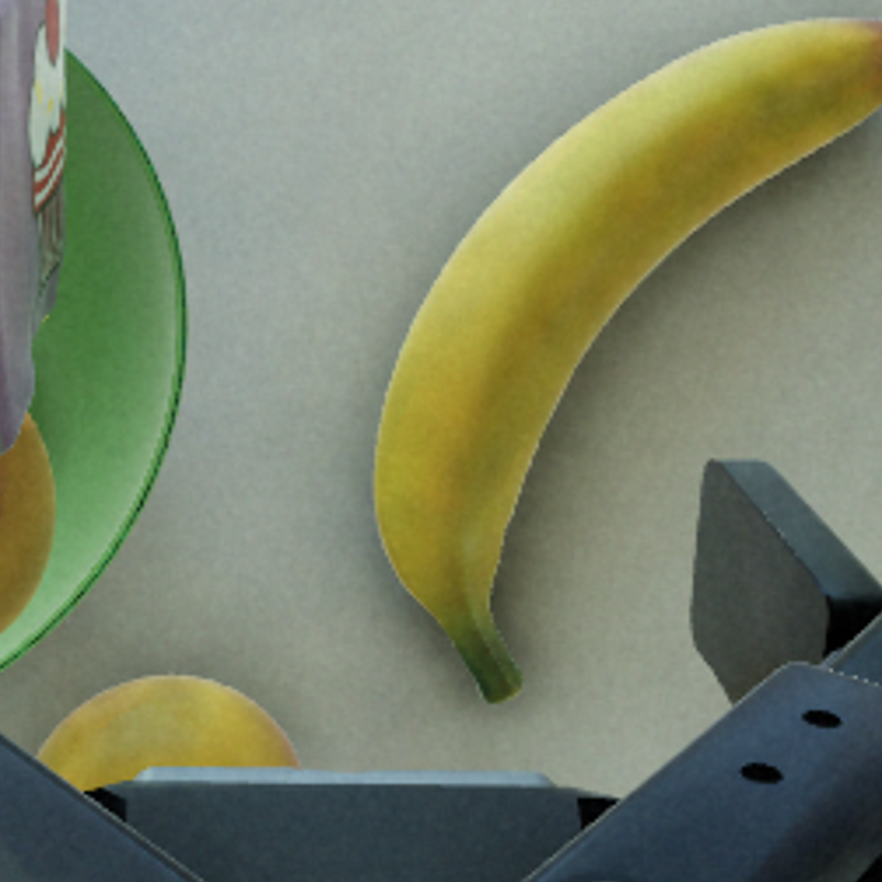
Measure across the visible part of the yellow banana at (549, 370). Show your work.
True size ~ 14.9 cm
Edges: (409, 594), (765, 28)
Size in the image = sqrt((765 - 409)**2 + (594 - 28)**2) = 669 px
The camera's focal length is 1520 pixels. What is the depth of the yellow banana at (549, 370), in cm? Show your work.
Distance from the camera = focal length * true size / size in the image = 1520 * 14.9 / 669 = 33.9 cm
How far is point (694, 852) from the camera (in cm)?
8.5
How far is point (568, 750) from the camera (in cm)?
34.4
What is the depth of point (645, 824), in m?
0.09
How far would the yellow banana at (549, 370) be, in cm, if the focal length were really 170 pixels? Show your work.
Distance from the camera = focal length * true size / size in the image = 170 * 14.9 / 669 = 3.8 cm
